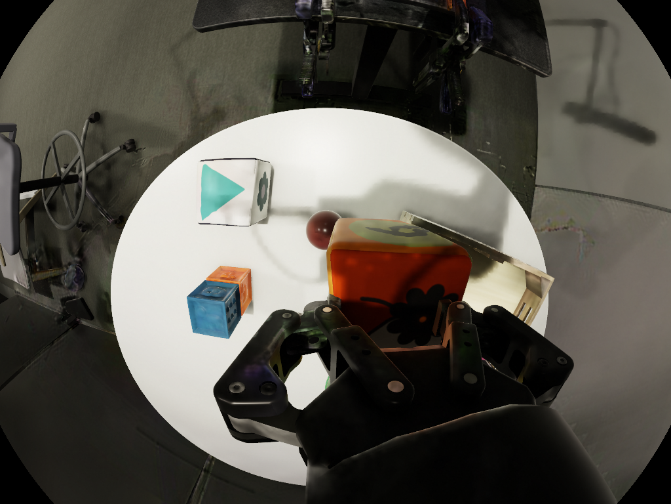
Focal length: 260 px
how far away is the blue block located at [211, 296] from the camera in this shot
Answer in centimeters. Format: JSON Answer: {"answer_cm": 29.7}
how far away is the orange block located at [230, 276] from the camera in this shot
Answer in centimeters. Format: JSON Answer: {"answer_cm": 35.2}
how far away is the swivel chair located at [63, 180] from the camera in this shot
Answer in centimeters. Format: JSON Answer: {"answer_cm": 74.3}
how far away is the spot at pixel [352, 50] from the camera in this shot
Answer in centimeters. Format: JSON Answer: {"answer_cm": 88.8}
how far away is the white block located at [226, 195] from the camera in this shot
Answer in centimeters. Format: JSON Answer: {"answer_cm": 27.7}
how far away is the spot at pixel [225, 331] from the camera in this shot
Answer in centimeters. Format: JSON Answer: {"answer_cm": 29.7}
